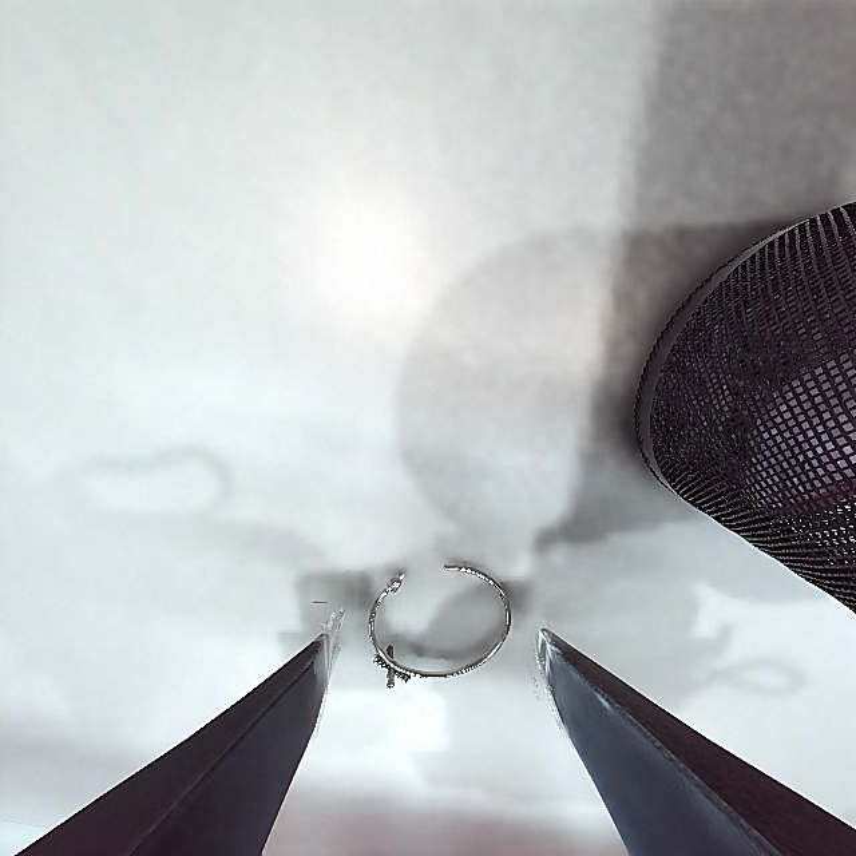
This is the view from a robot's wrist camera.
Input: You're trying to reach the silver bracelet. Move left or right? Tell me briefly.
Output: Left for the silver bracelet.
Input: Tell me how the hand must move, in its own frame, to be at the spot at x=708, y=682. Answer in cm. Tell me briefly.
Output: Go 11 centimetres right, 3 centimetres down and 2 centimetres forward.
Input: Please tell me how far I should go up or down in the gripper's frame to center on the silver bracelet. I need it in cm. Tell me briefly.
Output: Target offset 2 centimetres down.
